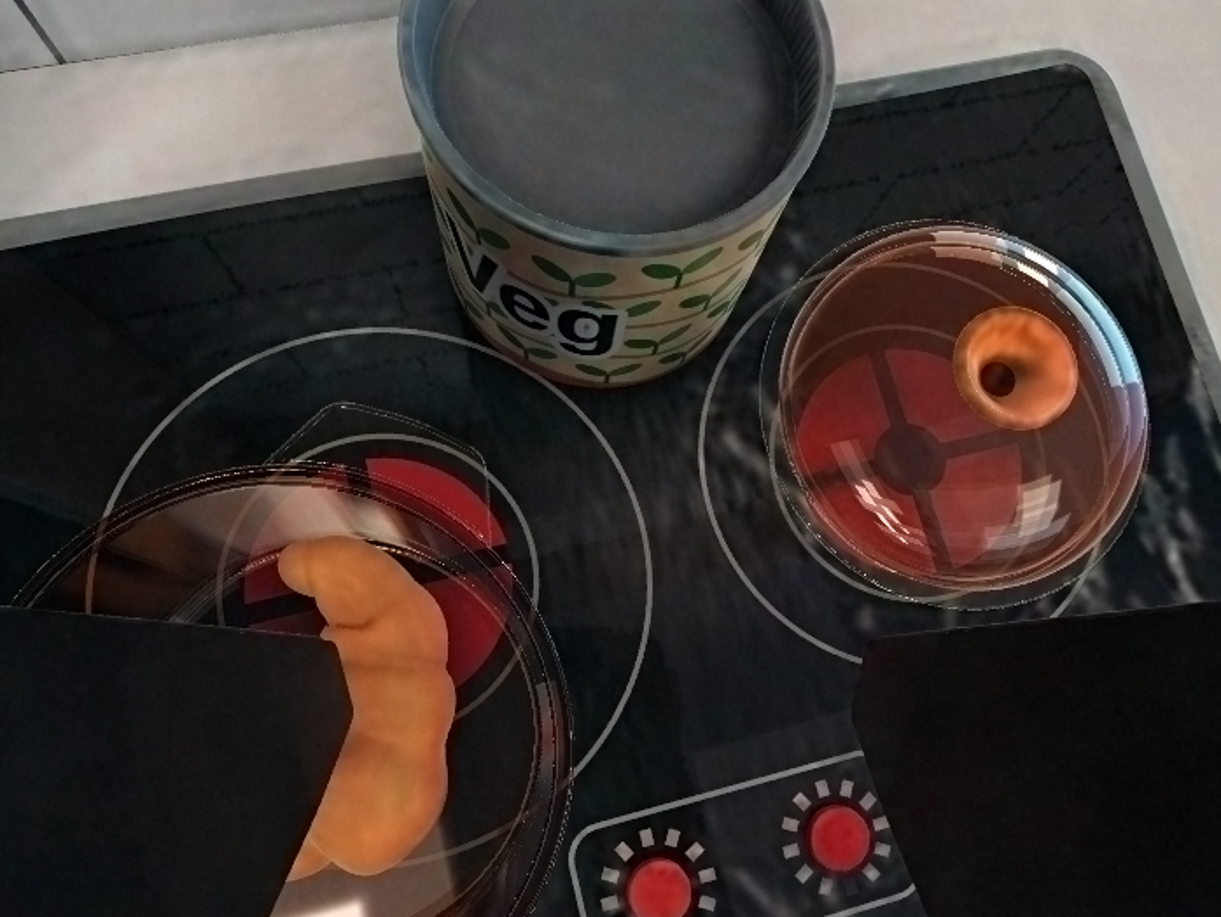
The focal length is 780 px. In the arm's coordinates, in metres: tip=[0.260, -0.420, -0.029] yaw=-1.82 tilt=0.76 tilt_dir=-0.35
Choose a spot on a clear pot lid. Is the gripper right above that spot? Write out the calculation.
Clear pot lid: pixel (989, 445)
Spot straight below the gripper: (576, 678)
Error right in the image ≈ 0.079 m
Error up in the image ≈ 0.045 m
Image right, in the arm's axes = (cos(yaw), sin(yaw)) = (cos(-1.82), sin(-1.82)) = (-0.247, -0.969)
Image up, in the arm's axes = (-sin(yaw), cos(yaw)) = (0.969, -0.247)
Move = error right × image right + error up × image up = 0.079 × (-0.247, -0.969) + 0.045 × (0.969, -0.247) = (0.024, -0.088) m
Goal = tip + move = (0.260, -0.420) + (0.024, -0.088) = (0.284, -0.508) m
Length of the move = √(0.024² + (-0.088)²) = 0.091 m
Lined up (within 0.02 m)? 0.091 ≥ 0.02, so no
